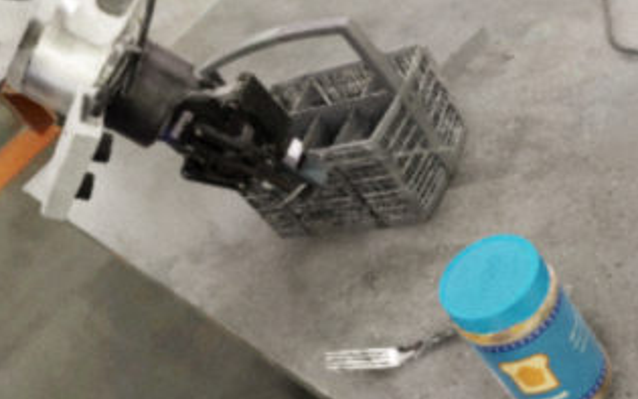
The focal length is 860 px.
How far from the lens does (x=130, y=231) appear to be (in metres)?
1.24

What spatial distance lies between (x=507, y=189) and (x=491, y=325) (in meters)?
0.30

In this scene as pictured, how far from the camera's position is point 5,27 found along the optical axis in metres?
0.51

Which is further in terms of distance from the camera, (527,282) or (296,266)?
(296,266)

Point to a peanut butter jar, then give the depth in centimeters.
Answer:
(574, 371), 58.6 centimeters

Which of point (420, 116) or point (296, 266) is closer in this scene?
point (420, 116)

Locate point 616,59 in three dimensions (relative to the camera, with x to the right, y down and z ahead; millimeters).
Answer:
(302, -142, 880)

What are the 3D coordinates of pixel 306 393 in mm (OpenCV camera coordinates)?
(-32, 506, 2270)

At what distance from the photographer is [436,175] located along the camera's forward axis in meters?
0.88

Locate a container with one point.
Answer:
(489, 304)

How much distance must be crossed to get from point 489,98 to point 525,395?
440mm

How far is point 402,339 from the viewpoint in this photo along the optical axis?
767mm

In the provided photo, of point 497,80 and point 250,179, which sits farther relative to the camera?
point 497,80

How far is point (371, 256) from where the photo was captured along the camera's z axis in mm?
877

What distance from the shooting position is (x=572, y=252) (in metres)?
0.73

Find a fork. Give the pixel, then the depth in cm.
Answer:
(416,349), 74.4 cm

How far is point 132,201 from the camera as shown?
4.297 ft

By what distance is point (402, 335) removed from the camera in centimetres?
77.1

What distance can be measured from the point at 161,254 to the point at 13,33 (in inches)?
25.17

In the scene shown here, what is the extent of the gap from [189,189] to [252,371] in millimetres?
1334
